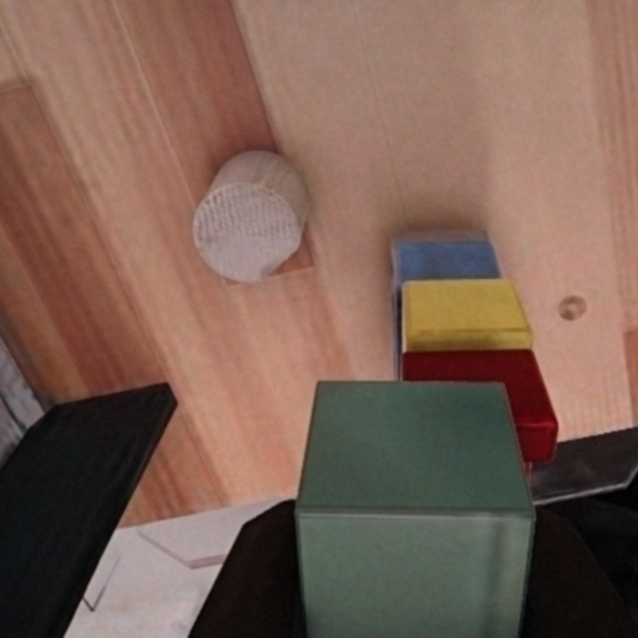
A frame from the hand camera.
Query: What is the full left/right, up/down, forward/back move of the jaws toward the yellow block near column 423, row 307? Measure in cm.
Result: In the end effector's own frame, reaching the yellow block near column 423, row 307 takes a move of 0.5 cm to the right, 0.9 cm up and 6.9 cm forward.
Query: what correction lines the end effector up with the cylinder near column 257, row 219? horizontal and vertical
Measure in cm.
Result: To aim the arm at the cylinder near column 257, row 219, jog it 3.7 cm to the left and 1.9 cm up.
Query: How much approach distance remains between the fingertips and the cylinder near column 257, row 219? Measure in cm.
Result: The axial distance from the jaws to the cylinder near column 257, row 219 is 10.0 cm.
